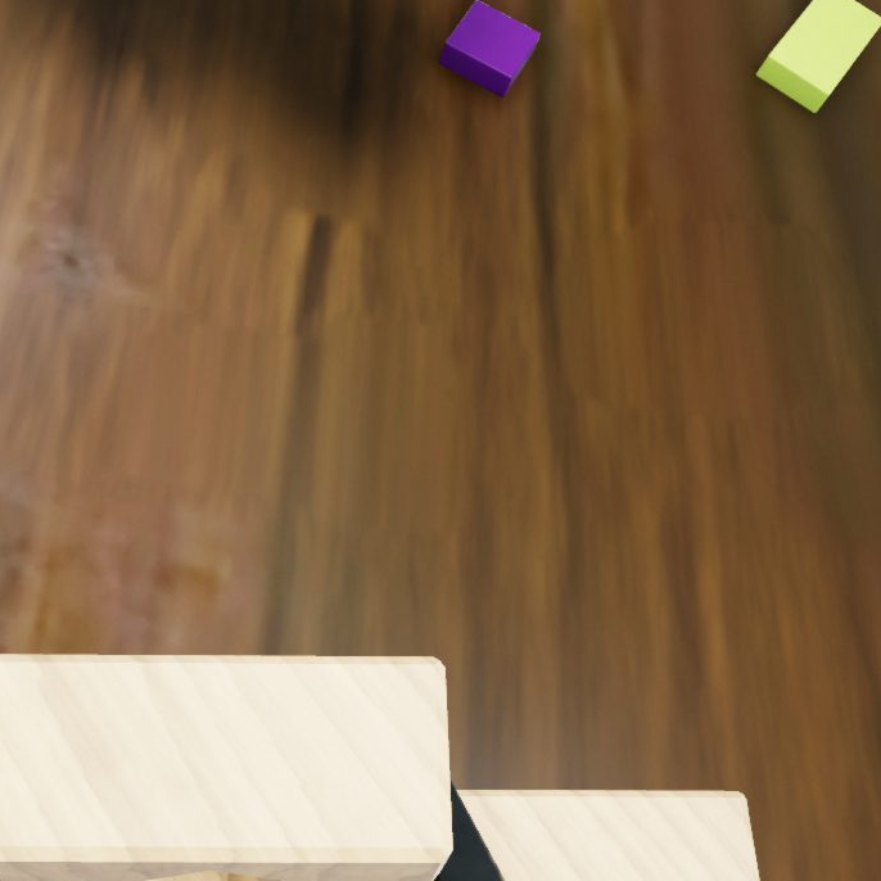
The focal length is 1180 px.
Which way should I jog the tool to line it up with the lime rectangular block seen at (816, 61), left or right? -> Right.
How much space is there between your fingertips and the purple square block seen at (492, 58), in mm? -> 339mm.
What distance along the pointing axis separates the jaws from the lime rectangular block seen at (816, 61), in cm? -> 36cm.
